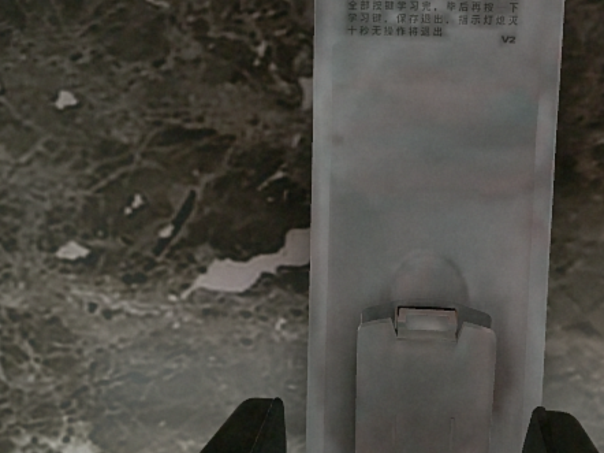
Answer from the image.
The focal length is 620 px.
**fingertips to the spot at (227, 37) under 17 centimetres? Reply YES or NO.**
YES

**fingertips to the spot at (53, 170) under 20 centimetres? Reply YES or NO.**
YES

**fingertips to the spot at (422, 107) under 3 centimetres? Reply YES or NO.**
NO

